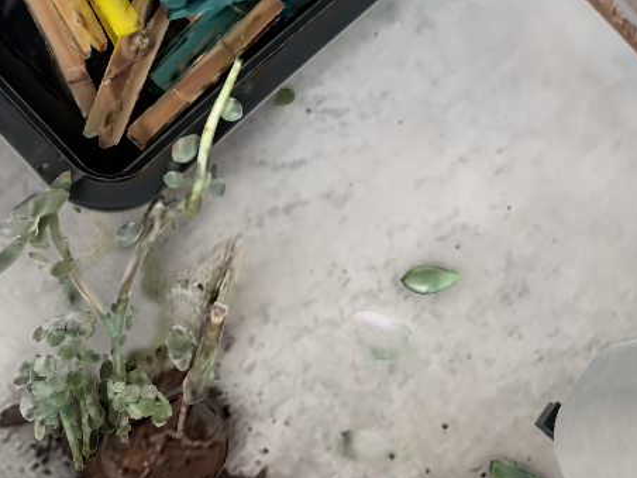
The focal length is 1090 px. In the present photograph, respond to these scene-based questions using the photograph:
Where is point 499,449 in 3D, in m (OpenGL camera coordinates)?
(0.076, -0.088, -0.458)

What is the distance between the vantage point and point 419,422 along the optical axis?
453 millimetres

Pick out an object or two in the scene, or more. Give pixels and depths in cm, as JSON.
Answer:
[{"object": "loose green succulent leaf", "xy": [429, 275], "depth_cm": 45.9}, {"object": "yellow clothes peg", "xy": [116, 21], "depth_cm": 42.3}, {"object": "uprooted succulent", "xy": [186, 454], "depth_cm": 40.5}]

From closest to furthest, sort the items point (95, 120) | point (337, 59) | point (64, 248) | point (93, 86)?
point (64, 248), point (95, 120), point (93, 86), point (337, 59)

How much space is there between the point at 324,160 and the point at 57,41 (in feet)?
0.391

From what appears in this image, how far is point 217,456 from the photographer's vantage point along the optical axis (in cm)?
41.3

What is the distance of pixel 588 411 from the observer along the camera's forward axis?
25.5 centimetres

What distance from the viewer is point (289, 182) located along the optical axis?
0.457 meters

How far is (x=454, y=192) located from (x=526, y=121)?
4.8 cm

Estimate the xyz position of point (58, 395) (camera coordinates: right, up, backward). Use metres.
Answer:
(-0.084, -0.051, -0.356)

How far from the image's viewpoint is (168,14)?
1.419 feet

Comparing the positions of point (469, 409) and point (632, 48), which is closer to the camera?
point (469, 409)

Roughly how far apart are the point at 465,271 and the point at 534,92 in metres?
0.089

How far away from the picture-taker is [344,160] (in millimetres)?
463

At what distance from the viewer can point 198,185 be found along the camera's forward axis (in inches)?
15.05

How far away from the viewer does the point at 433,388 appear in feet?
1.497

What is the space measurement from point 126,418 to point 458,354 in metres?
0.144

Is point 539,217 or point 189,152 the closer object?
point 189,152
